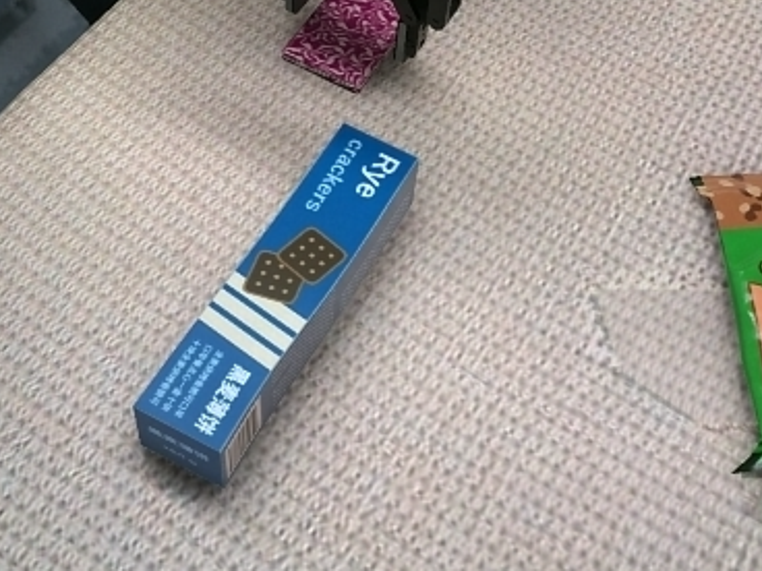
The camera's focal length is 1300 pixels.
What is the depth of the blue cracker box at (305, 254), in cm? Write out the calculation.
Physical span ~ 21.1 cm
Edges: (169, 460), (382, 140)
Span in pixels = sqrt((382 - 169)**2 + (460 - 140)**2) = 384 px
Depth = focal length * physical span / span in pixels = 1300 * 21.1 / 384 = 71.4 cm
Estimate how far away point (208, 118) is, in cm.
79.3
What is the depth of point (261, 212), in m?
0.758
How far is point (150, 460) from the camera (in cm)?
66.0
